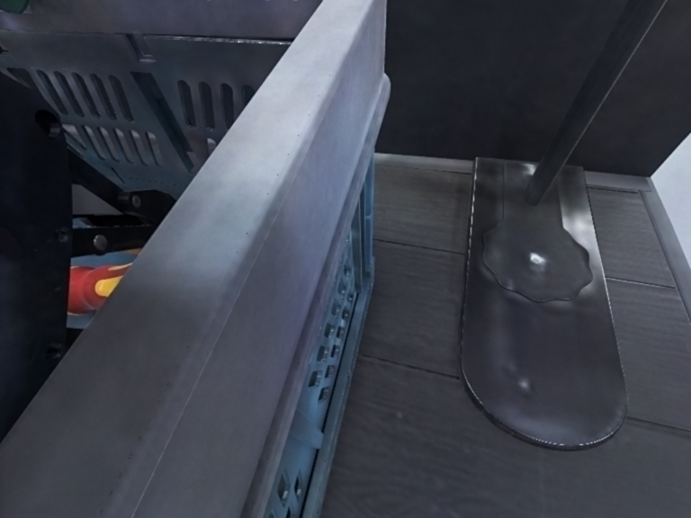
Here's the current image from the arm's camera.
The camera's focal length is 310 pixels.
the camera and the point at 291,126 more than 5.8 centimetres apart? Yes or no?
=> no
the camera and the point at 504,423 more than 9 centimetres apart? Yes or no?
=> yes
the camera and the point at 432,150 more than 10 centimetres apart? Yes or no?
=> yes
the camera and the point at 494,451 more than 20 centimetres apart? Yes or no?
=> no
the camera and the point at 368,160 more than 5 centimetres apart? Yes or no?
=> yes
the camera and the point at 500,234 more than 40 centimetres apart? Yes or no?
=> no
